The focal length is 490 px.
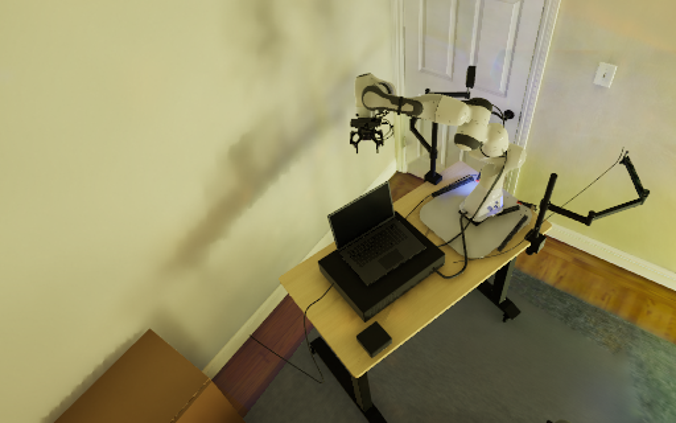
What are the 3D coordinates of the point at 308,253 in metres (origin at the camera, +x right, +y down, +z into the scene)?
(-0.206, 0.288, 3.369)

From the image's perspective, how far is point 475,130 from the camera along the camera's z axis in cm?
191.6

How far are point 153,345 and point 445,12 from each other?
2330mm

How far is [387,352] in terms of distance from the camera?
6.719 ft

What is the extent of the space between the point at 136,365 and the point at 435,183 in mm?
1724

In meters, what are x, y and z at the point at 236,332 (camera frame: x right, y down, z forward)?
(-0.631, 0.754, 3.038)

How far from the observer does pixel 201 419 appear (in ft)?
7.21

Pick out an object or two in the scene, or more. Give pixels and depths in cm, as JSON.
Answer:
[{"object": "laptop", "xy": [378, 263], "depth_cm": 222.0}]

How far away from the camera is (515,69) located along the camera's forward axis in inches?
106.75

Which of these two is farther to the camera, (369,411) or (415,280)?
(369,411)

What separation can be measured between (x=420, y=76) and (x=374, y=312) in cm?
172.0

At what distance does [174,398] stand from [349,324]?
2.680 feet

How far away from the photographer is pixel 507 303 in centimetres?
300.0

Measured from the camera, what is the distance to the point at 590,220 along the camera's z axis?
2.03m

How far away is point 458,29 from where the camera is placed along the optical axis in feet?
9.07

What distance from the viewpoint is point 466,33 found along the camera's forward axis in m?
2.75

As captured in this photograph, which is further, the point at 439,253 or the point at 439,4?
the point at 439,4

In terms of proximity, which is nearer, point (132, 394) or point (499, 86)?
point (132, 394)
